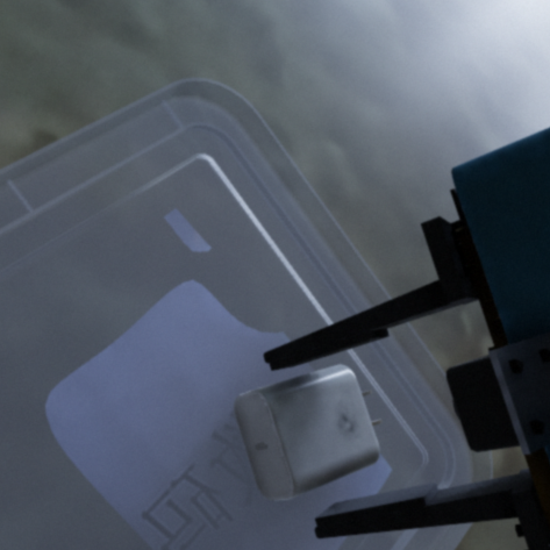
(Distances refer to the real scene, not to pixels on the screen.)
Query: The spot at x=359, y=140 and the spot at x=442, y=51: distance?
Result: 102 millimetres
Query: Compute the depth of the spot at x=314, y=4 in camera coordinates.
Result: 365 millimetres
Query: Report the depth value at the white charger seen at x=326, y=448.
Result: 244 millimetres
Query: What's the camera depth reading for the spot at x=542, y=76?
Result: 458 millimetres
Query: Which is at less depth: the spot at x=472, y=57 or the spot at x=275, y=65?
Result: The spot at x=275, y=65
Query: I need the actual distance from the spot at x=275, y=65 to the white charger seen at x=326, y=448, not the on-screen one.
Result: 191 millimetres
